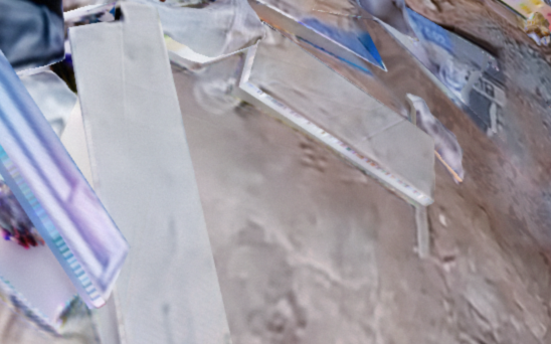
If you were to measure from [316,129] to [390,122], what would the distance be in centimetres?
17.5

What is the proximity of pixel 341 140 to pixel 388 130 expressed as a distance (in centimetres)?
12.2

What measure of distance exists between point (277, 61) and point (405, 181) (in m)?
0.287

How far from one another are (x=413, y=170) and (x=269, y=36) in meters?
0.323

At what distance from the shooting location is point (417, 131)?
2492 mm

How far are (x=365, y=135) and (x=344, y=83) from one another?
0.280 ft

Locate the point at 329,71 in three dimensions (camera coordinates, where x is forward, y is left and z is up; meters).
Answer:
(2.388, -0.082, 0.152)

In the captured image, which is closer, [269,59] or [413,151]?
[269,59]

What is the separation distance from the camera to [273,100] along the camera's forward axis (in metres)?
2.273

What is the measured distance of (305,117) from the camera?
2.305 meters

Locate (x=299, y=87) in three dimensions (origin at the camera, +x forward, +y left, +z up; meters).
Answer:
(2.322, -0.035, 0.125)

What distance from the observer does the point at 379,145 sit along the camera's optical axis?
2.407 metres

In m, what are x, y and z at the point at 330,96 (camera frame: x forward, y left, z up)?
(2.367, -0.082, 0.114)

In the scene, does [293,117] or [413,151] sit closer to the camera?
[293,117]

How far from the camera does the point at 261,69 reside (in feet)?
7.468

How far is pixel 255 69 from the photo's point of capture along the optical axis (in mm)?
2267

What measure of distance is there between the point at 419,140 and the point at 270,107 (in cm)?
31.1

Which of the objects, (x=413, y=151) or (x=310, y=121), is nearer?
(x=310, y=121)

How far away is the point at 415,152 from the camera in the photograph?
8.092 feet

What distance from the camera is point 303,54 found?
7.737ft

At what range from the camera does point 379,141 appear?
2.411m
